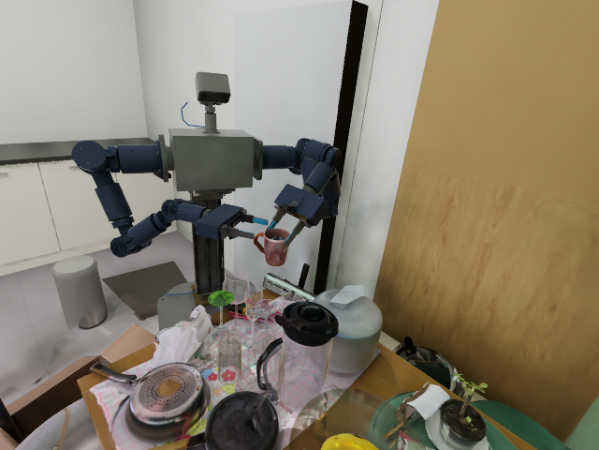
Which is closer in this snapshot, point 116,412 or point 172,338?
point 116,412

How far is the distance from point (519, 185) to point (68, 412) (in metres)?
1.513

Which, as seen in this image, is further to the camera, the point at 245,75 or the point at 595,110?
the point at 245,75

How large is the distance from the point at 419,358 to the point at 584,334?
54.4 centimetres

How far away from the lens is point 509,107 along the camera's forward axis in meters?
1.024

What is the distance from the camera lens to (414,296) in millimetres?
1449

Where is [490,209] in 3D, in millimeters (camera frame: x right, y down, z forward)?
(703, -57, 1136)

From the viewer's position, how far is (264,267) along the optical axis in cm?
208.5

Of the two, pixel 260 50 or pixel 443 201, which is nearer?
pixel 443 201

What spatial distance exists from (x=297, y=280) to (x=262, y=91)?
109.6 centimetres

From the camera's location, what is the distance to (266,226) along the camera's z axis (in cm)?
195.8

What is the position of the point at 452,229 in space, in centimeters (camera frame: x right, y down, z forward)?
(61.9, 1.7, 125.0)

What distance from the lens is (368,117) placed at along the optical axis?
139.9 cm

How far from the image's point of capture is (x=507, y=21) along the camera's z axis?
974 millimetres

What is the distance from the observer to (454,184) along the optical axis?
1.203m

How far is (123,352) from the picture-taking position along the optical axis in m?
1.255

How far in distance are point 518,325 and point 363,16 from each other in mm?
1362
